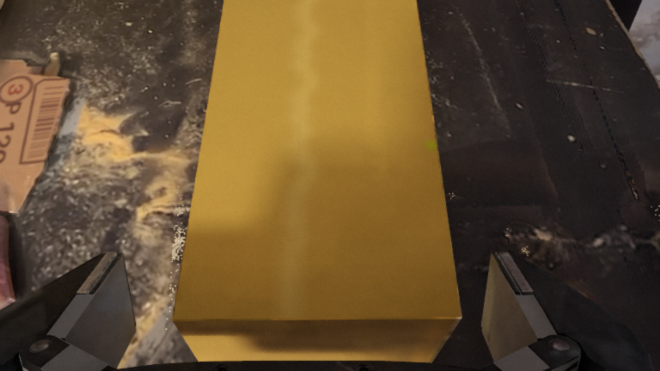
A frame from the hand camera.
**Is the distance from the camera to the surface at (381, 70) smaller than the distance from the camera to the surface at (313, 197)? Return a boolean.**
false

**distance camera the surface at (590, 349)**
Depth: 11 cm.

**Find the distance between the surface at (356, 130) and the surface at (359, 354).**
Looks like 8 cm.

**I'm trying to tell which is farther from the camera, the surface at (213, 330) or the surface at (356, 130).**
The surface at (356, 130).

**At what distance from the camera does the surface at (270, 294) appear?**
Looks like 15 cm.

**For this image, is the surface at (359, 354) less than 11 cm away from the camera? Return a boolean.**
false

